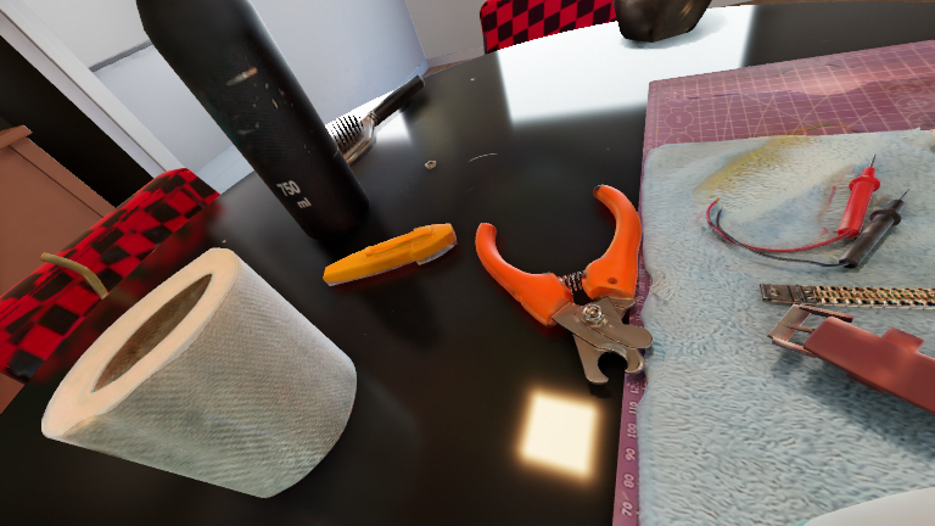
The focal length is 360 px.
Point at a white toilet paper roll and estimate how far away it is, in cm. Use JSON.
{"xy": [216, 382], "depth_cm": 13.8}
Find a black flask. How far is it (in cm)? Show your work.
Location: (247, 90)
Edges: (223, 131), (294, 73)
Size in pixels = sqrt((294 - 223)**2 + (131 - 73)**2) = 92 px
Real size ~ 6.7 cm
Distance = focal length * real size / size in pixels = 360 * 6.7 / 92 = 26.2 cm
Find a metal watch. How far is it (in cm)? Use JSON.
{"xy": [861, 298], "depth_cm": 15.9}
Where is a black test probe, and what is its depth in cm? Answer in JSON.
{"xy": [858, 248], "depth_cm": 16.9}
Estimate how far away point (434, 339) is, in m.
0.224
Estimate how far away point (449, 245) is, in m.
0.273
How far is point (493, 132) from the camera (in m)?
0.387
